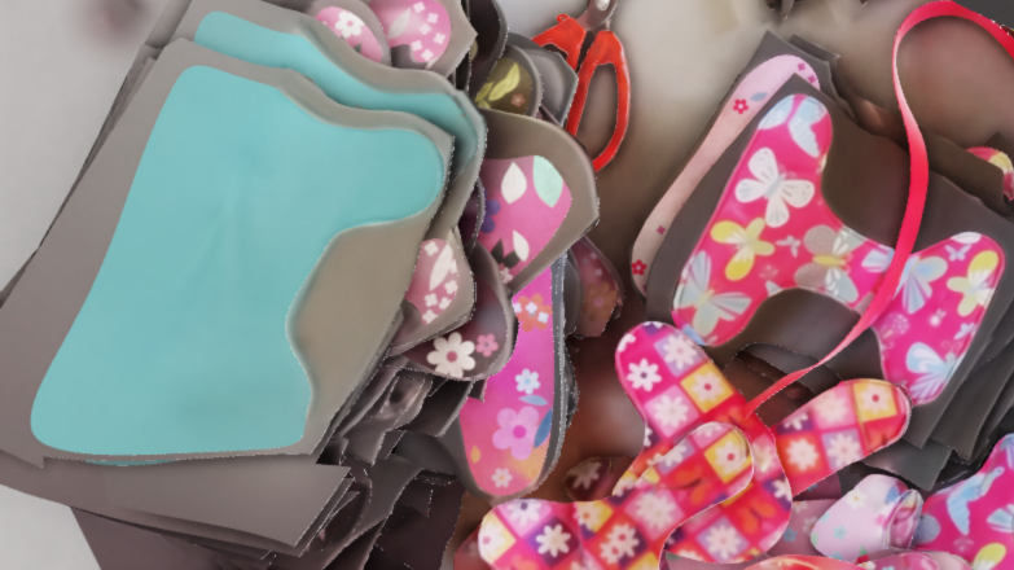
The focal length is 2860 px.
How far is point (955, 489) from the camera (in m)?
1.897
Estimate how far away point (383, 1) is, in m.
1.825
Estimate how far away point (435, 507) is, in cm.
190.2
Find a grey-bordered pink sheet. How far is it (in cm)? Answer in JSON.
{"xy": [764, 69], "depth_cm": 190.9}
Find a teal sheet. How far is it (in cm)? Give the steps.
Pixel: (262, 227)
Edges: (134, 460), (300, 73)
Apparent span = √((300 − 134)² + (460 − 73)²) = 421 px
True span ≈ 26.1 cm
Distance = focal length × true span / apparent span = 2860 × 26.1 / 421 = 177.3 cm
